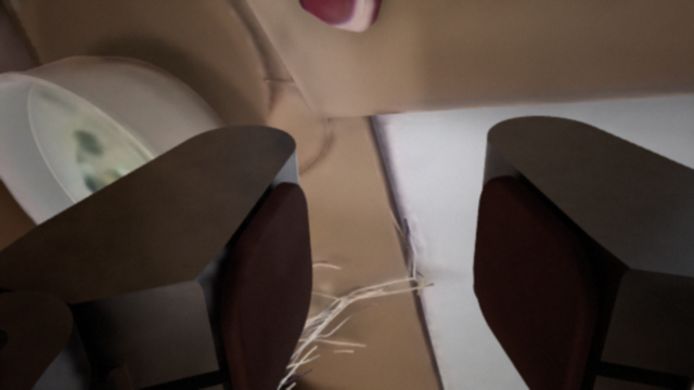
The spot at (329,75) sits 189 mm from the camera.
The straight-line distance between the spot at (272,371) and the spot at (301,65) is 123 mm.
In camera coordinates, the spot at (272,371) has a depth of 90 mm.
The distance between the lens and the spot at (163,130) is 199 mm.
